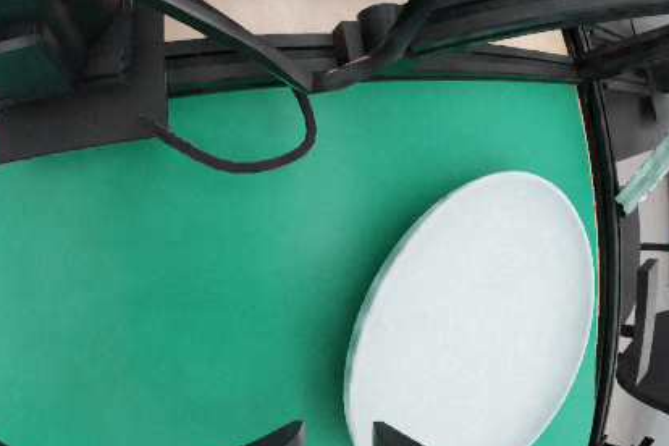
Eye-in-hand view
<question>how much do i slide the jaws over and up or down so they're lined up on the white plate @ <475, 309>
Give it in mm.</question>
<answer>78 to the right, 16 up</answer>
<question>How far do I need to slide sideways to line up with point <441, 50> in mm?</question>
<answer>43 to the right</answer>
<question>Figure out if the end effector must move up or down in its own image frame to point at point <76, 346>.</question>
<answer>up</answer>
